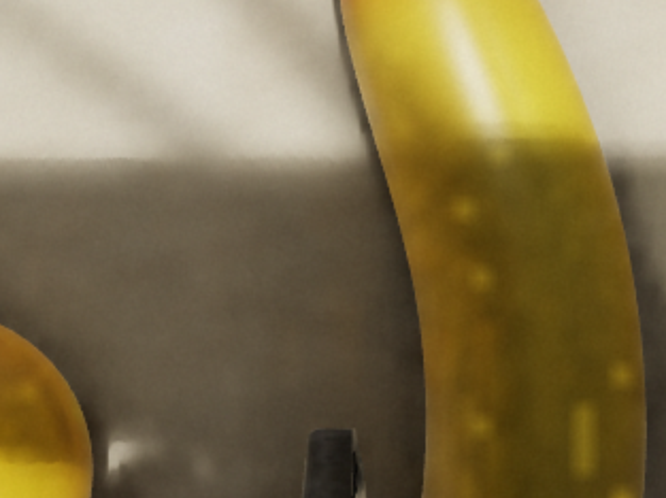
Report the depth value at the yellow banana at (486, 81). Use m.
0.159
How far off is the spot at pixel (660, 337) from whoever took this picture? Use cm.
19.9
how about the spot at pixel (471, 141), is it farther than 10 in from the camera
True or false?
false
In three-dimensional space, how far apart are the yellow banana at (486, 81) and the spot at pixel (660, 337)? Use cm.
6.8
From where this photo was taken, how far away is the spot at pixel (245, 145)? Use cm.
19.0
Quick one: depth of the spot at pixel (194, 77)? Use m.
0.188
